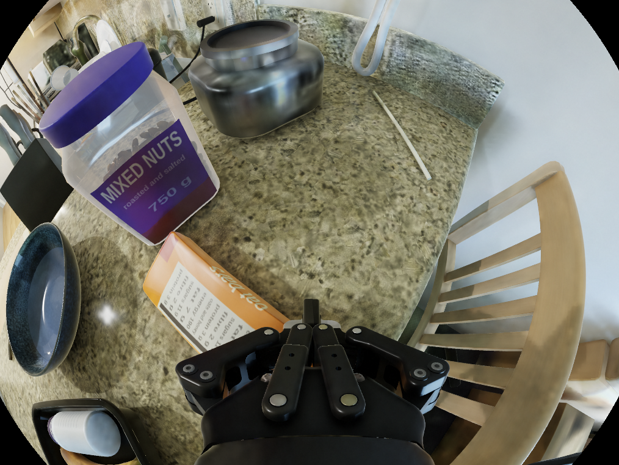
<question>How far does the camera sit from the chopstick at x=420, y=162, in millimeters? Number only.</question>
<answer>262</answer>
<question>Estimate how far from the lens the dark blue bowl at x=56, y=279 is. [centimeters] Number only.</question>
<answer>19.4</answer>
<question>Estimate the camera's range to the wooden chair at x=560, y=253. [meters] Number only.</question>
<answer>0.171</answer>
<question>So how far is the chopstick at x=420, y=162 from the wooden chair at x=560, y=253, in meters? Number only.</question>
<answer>0.213</answer>
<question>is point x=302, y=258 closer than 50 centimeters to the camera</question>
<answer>yep</answer>
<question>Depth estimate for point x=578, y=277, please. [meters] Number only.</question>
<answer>0.133</answer>
